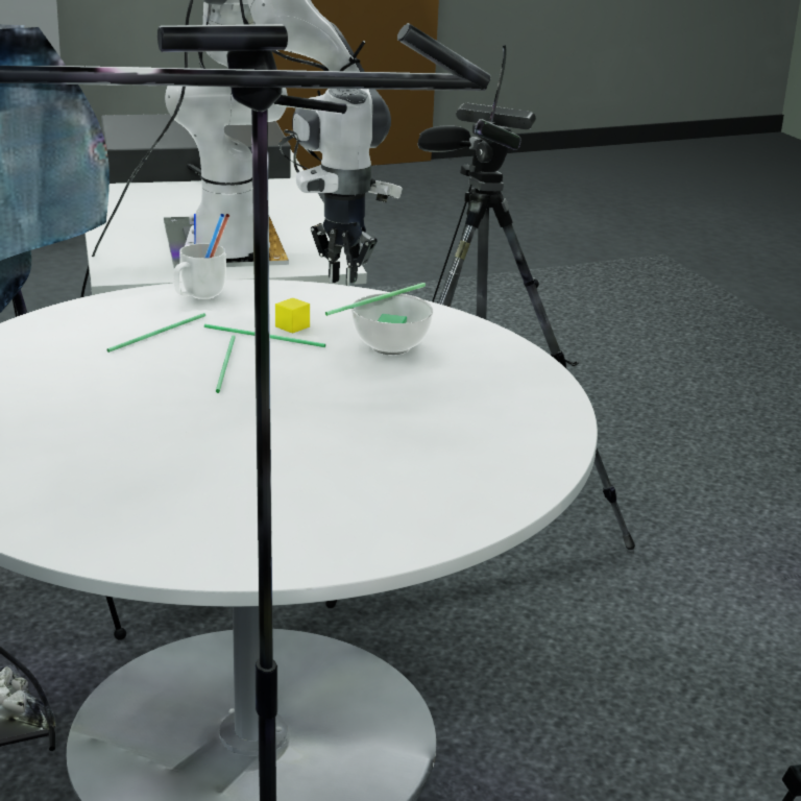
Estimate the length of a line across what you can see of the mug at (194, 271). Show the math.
Actual size ≈ 11.0 cm
Edge pixels: (174, 271), (226, 271)
Size in pixels = 226 - 174 = 52 px
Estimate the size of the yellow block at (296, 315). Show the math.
Actual size ≈ 6.7 cm
Edge pixels: (275, 315), (309, 315)
Size in pixels = 309 - 275 = 34 px
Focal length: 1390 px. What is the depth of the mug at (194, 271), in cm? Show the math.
Distance = focal length * actual size / size in pixels = 1390 * 11.0 / 52 = 294.0 cm
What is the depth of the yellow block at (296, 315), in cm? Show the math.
Distance = focal length * actual size / size in pixels = 1390 * 6.7 / 34 = 273.9 cm
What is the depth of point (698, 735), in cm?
280.0
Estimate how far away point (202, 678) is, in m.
2.888
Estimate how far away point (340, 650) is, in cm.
299.5
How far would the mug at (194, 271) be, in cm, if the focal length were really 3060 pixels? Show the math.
Distance = focal length * actual size / size in pixels = 3060 * 11.0 / 52 = 647.3 cm
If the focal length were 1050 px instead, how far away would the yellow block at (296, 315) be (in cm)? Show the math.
Distance = focal length * actual size / size in pixels = 1050 * 6.7 / 34 = 206.9 cm
